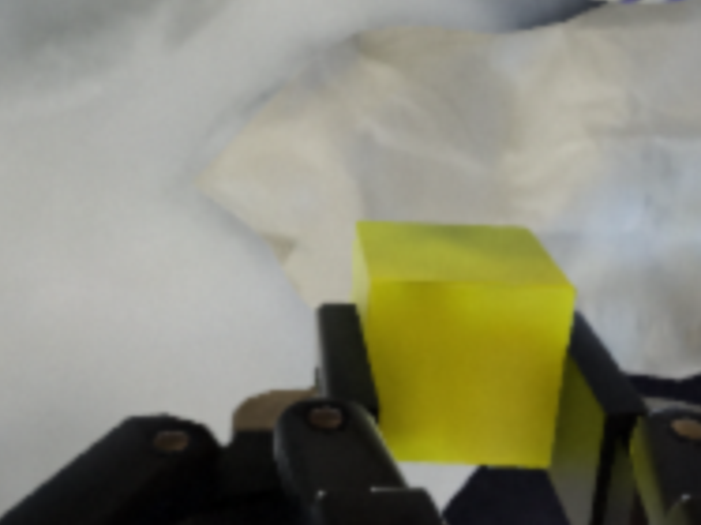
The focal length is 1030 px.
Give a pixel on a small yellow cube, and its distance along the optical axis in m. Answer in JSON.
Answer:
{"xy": [444, 286], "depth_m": 0.149}

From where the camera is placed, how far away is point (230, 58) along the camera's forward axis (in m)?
0.36

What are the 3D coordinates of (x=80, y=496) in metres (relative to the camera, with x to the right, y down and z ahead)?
(-0.028, 0.024, 0.104)

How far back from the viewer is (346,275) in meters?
0.34

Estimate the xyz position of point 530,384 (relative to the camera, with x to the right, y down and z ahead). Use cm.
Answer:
(2.6, 1.8, 15.5)

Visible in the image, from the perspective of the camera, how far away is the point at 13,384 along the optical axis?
40.6cm

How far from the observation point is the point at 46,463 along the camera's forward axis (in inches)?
16.49

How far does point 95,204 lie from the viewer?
0.38 m

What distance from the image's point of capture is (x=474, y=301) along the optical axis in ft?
0.49

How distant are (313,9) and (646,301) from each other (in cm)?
16.4

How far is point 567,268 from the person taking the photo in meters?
0.37

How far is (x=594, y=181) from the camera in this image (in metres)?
0.34

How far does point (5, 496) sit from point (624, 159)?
28.1 centimetres
